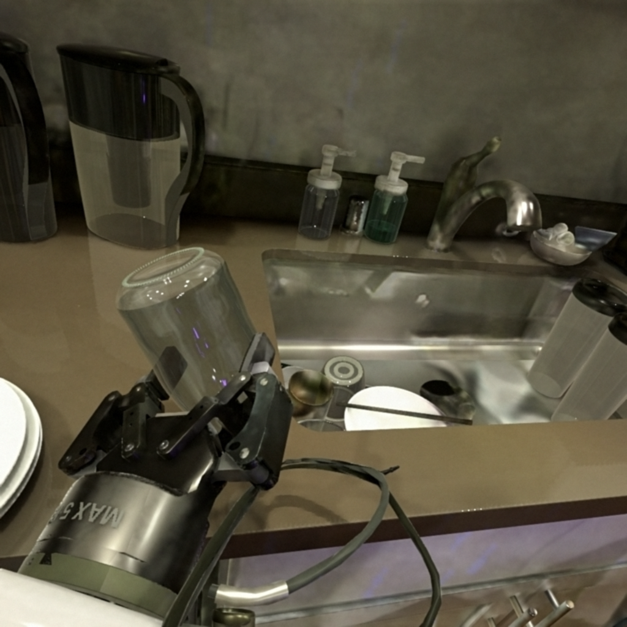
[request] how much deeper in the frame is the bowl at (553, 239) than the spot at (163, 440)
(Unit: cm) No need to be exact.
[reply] 72 cm
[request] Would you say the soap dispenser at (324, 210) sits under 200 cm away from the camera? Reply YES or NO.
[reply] YES
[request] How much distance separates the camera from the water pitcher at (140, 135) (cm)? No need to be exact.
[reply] 56 cm
